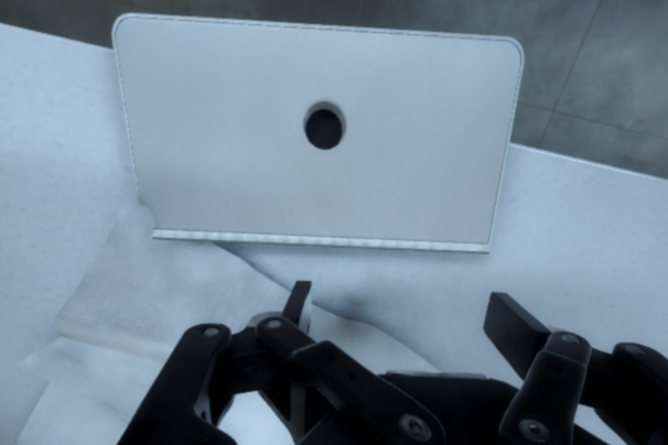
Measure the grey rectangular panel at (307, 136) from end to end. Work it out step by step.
True size ≈ 17.6 cm
Opposite edges: (125, 125), (507, 148)
Apparent size = √((507 − 125)² + (148 − 125)²) = 383 px
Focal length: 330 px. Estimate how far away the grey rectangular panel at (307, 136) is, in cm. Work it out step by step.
Distance = focal length × true size / apparent size = 330 × 17.6 / 383 = 15.2 cm
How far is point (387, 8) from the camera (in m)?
0.859
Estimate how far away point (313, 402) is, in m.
0.091
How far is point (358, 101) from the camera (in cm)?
14.9
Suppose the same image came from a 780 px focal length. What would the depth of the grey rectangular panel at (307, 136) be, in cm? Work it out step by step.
Distance = focal length × true size / apparent size = 780 × 17.6 / 383 = 35.8 cm
